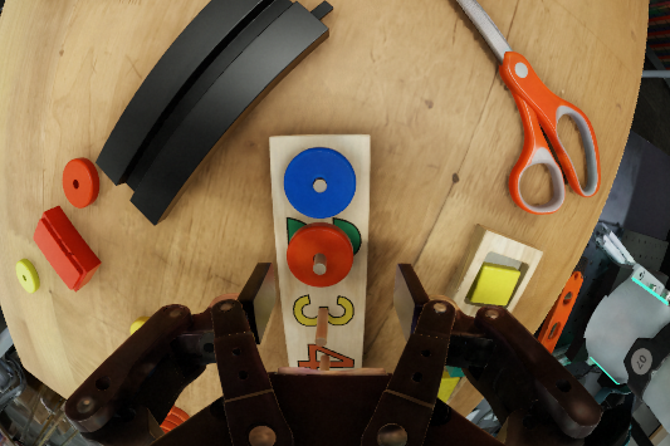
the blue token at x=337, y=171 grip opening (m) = 0.036
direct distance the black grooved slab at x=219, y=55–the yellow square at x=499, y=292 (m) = 0.229
